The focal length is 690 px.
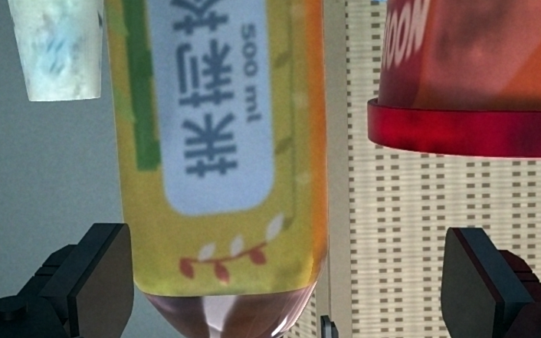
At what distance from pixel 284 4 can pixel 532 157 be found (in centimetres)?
7.8

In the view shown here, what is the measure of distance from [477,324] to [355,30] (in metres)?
0.961

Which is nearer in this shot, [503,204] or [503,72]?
[503,72]

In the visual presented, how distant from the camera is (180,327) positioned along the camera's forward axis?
20.6 cm

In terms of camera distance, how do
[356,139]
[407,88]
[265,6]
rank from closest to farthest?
[265,6]
[407,88]
[356,139]

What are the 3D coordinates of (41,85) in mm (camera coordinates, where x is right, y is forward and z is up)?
(-169, 513, 62)

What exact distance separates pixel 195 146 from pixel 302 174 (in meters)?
0.030

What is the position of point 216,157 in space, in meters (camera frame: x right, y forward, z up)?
(-0.015, 0.185, 0.003)

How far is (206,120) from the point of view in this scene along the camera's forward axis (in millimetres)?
184

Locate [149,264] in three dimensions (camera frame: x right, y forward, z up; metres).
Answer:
(-0.034, 0.193, -0.027)

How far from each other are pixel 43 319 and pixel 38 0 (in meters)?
0.436

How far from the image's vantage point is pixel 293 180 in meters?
0.186

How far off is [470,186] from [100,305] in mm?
1017

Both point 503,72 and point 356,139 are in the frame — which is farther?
point 356,139

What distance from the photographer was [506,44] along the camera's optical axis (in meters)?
0.187

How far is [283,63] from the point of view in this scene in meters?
0.181

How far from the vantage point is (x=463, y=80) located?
0.195m

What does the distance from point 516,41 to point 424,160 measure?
2.994 feet

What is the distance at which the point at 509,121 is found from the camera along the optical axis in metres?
0.183

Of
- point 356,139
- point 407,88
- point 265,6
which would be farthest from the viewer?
point 356,139

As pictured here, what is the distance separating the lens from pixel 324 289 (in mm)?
1124

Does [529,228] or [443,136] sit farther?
[529,228]

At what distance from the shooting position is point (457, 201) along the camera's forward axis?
1.090 m
